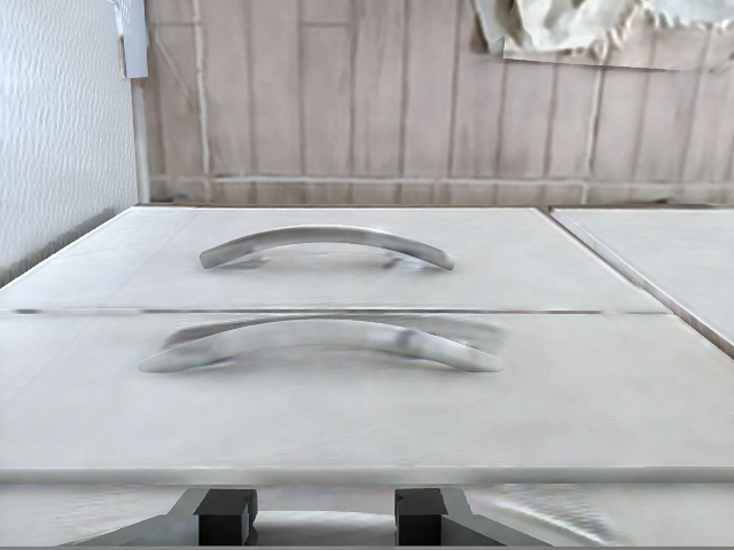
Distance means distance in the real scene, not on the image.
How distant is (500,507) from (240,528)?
0.377ft

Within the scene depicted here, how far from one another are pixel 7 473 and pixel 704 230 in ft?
1.72

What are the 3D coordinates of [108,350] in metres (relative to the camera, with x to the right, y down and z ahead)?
(-0.125, 0.036, 0.305)

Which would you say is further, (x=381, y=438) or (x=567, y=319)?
(x=567, y=319)

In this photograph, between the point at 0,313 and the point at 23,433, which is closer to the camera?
the point at 23,433

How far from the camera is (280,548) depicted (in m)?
0.09

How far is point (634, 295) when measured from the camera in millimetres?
380

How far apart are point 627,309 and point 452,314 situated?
100 millimetres

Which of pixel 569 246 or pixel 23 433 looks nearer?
pixel 23 433

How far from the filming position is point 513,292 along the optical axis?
381 millimetres

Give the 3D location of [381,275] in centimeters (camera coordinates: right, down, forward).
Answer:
(0.9, 0.0, 40.9)

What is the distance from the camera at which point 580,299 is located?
0.37 m

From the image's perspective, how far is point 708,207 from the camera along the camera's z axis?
2.007 feet

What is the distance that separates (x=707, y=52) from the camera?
2.287ft

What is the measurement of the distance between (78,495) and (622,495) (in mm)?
184

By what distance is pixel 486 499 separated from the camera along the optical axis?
0.21 m

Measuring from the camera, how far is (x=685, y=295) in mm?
389

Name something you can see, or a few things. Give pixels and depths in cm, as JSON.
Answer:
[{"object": "drawer", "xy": [318, 425], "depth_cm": 24.2}]
